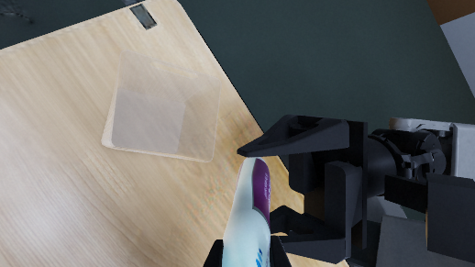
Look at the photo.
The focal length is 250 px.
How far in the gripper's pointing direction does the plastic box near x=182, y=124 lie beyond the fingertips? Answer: 0.247 m
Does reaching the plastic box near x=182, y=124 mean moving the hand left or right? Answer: Left
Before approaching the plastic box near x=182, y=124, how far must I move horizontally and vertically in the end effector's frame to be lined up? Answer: 0.098 m left, then 0.098 m down
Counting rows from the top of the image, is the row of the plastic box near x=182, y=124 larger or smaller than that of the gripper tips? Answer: Smaller
